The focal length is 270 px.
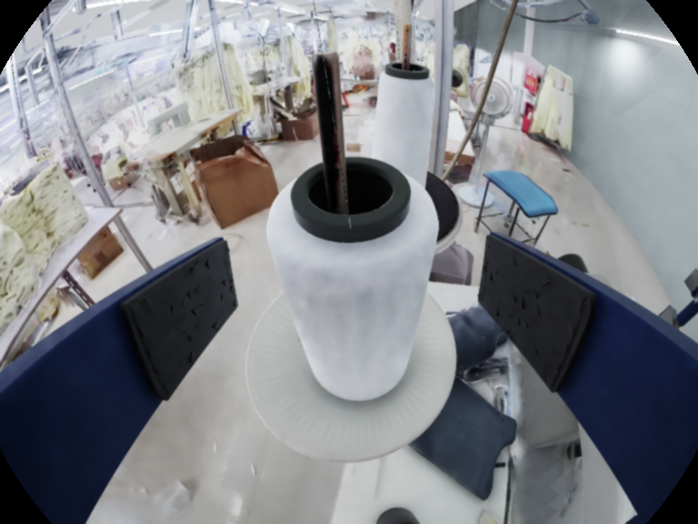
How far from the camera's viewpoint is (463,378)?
1.273 feet

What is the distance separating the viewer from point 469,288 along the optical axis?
522mm

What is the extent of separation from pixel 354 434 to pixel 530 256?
118 millimetres

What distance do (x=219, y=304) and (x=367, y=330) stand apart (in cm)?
4.7

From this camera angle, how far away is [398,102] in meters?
0.144

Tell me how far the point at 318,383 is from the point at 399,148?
0.504 ft

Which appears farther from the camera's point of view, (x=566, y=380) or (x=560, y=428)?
(x=560, y=428)

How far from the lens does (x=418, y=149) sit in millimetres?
169

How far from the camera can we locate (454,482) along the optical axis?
277 millimetres

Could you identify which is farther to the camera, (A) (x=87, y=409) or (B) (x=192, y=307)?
(B) (x=192, y=307)

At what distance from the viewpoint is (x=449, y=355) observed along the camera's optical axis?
0.146m

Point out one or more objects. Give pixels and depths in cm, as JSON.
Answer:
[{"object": "long thin brown rod", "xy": [513, 8], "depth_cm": 14.4}, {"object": "white thread cone", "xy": [352, 339], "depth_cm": 7.3}, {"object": "blue bench", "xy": [525, 198], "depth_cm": 135.5}]

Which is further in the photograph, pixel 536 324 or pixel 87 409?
pixel 536 324

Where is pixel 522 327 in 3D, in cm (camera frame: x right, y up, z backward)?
(4.6, -1.7, -6.1)

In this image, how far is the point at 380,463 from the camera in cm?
31.2

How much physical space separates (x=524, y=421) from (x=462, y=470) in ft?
0.444

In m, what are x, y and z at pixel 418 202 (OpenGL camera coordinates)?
(0.017, 0.014, -0.064)

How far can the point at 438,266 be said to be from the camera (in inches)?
49.10
